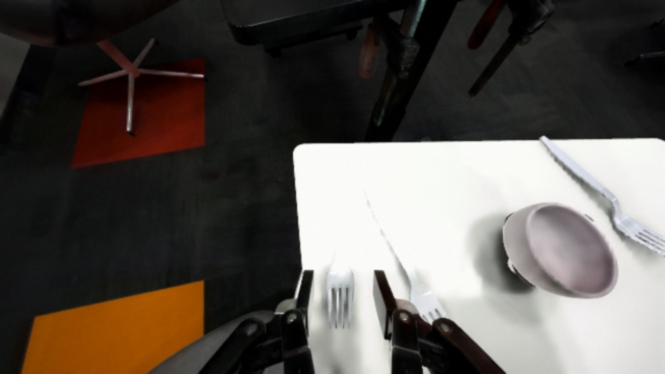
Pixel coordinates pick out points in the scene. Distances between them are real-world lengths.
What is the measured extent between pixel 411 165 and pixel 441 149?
44mm

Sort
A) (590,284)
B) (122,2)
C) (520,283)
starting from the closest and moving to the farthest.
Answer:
(590,284) < (520,283) < (122,2)

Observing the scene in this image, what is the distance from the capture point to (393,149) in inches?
9.67

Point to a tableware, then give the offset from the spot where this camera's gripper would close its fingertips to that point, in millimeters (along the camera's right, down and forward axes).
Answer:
[577,243], offset (212, -19, 29)

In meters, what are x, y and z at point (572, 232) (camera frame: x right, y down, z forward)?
(0.218, 0.041, 0.187)

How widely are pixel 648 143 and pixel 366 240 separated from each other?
37.1 centimetres

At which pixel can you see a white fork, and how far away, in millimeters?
(340, 273), 181 millimeters

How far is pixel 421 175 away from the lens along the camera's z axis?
0.768 feet

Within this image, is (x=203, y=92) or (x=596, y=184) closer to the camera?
(x=596, y=184)

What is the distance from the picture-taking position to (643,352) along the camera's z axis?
6.97 inches

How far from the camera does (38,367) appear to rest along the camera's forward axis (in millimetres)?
704

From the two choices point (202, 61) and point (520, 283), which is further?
point (202, 61)

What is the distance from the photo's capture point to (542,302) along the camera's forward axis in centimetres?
19.0

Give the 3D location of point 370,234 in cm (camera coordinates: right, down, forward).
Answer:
(3.9, 4.8, 21.0)

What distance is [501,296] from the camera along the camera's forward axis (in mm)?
191

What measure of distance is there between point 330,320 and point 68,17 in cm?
107.5

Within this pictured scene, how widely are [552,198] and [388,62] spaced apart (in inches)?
10.33

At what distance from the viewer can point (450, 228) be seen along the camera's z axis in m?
0.213

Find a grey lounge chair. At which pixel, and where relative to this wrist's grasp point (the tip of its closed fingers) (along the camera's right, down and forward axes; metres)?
(49, 17), offset (-0.810, -0.551, 0.425)

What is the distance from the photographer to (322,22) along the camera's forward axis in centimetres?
22.1
